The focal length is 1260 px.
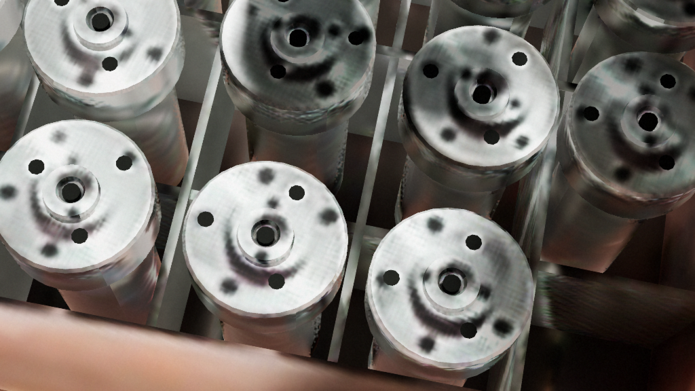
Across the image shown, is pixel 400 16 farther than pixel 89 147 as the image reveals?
Yes

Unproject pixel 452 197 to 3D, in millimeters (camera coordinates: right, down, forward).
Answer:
(26, 0, 311)

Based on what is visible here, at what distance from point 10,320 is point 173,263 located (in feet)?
0.265

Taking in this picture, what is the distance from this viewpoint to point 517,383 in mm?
296

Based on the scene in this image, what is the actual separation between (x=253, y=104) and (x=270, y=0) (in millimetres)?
25

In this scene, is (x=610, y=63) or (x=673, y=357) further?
(x=673, y=357)

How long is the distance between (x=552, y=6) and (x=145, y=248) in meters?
0.156

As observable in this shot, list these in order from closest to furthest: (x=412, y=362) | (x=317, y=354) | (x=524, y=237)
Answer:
(x=412, y=362) < (x=524, y=237) < (x=317, y=354)

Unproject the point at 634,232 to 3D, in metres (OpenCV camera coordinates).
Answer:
(0.073, 0.009, 0.323)

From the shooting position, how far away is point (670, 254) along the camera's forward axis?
35.5cm

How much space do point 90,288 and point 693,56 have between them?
7.69 inches

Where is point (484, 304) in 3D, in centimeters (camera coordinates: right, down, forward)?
(2.9, 2.3, 27.1)

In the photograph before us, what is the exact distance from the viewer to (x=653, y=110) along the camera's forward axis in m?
0.285

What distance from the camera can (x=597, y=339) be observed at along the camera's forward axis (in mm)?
355

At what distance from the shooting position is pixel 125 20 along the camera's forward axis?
287 mm

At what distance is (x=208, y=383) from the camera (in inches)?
8.84

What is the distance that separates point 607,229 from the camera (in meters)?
0.314

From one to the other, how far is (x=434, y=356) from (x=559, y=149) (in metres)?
0.062

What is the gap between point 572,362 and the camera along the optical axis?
35.2 cm

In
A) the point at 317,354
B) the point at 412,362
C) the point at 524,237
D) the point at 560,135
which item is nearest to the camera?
the point at 412,362

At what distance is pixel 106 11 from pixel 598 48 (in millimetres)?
127

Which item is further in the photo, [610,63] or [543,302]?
[543,302]

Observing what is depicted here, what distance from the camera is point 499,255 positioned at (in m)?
0.275
